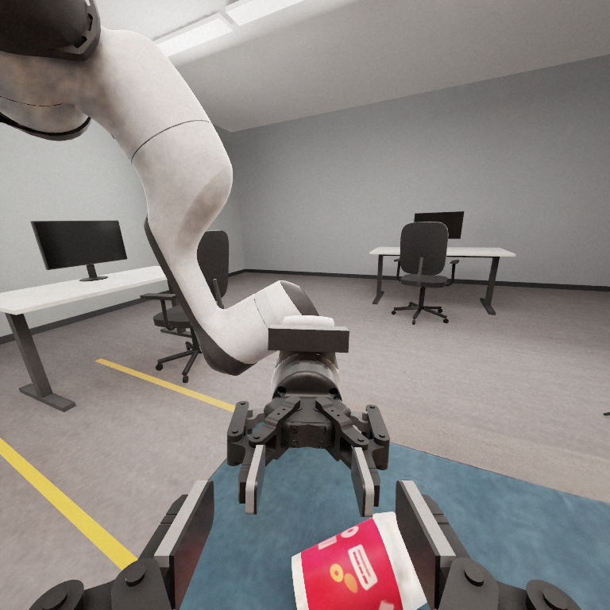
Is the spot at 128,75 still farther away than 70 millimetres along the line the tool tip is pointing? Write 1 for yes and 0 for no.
1

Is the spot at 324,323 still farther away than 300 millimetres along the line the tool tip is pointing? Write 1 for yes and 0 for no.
0

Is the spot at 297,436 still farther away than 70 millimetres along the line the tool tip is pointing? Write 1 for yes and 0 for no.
1

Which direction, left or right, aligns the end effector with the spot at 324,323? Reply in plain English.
It's right for the spot at 324,323.

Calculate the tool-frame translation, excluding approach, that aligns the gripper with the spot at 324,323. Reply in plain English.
To center the spot at 324,323 on the tool axis, the gripper moves 24 millimetres to the right and 58 millimetres up.

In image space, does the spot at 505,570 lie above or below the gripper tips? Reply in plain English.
The spot at 505,570 appears below the gripper tips in the photo.

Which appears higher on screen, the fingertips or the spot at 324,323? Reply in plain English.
The spot at 324,323 is higher in the picture.

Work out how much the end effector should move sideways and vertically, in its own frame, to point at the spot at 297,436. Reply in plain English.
You'd move 6 millimetres to the left and 25 millimetres down.

